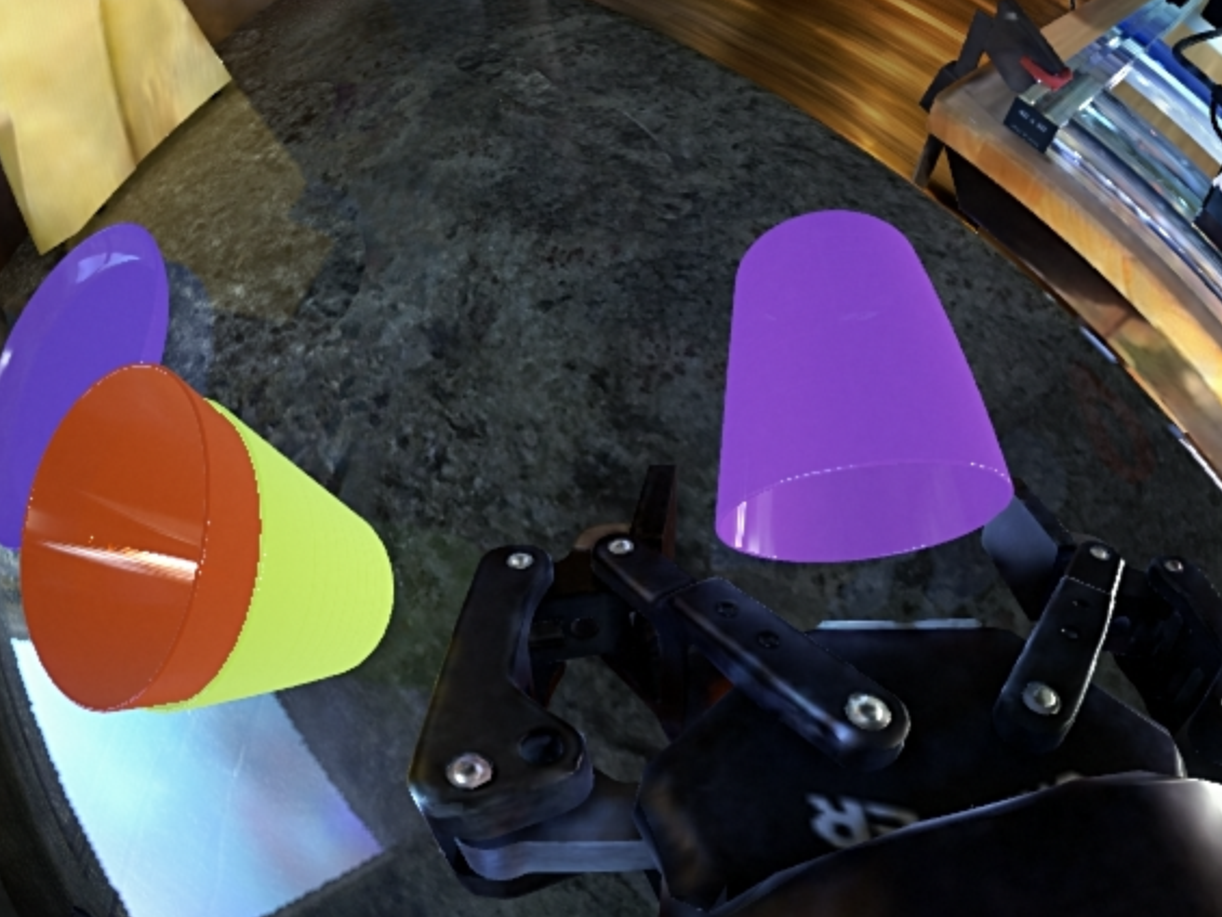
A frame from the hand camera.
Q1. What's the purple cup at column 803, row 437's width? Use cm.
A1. approx. 6.2 centimeters

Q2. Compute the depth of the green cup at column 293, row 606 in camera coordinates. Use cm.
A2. approx. 11.7 centimeters

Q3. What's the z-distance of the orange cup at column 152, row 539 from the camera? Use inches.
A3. approx. 5.2 inches

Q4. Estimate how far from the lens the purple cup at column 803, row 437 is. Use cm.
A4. approx. 12.6 centimeters

